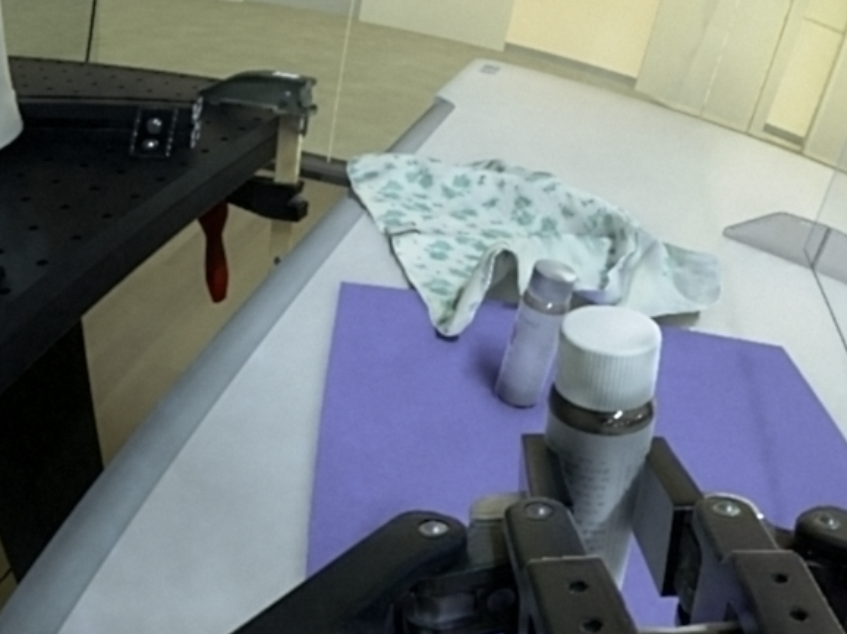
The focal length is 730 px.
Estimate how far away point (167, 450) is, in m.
0.308
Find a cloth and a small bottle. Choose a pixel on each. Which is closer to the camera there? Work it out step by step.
Cloth: pixel (472, 243), depth ≈ 52.0 cm
Small bottle: pixel (539, 321), depth ≈ 34.1 cm
Comparison: 34.1 < 52.0
Closer: small bottle
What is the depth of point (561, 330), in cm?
14.4
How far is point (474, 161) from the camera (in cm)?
65.3
